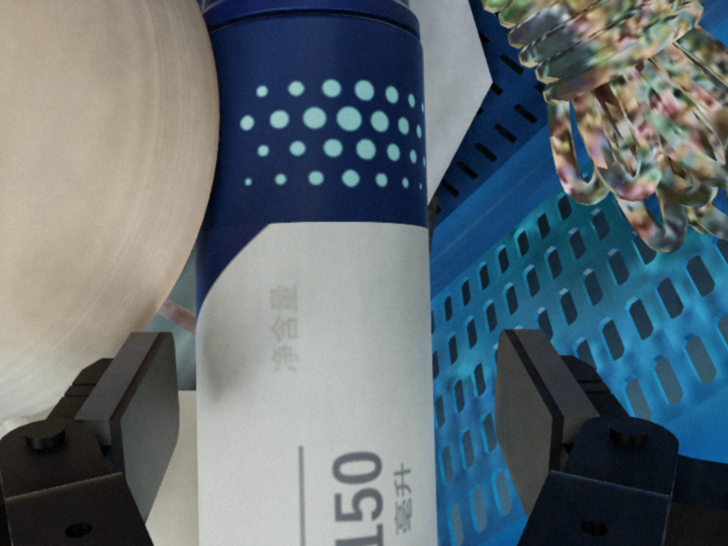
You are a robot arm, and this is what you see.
Question: Estimate how far from the lens point [152, 487] is. Answer in a sentence.
Answer: From the lens, point [152, 487] is about 13.3 cm away.

Question: Camera-to-point [69, 26] range? Answer in a sentence.
Answer: Point [69, 26] lies at roughly 12.8 cm from the camera.

Question: From the camera, how far is point [173, 303]? Answer in a sentence.
Answer: The distance between the lens and point [173, 303] is 23.3 cm.

Question: How far back from the lens is point [256, 188]? Answer in a sentence.
Answer: Point [256, 188] lies at roughly 15.3 cm from the camera.

Question: Judge whether point [489, 289] lies more than 47 cm away from the camera. Reply YES or NO.
Answer: NO

Question: Along the viewing direction, how far away is point [76, 537]? Answer in a sentence.
Answer: Point [76, 537] appears at a camera distance of 7.8 cm.

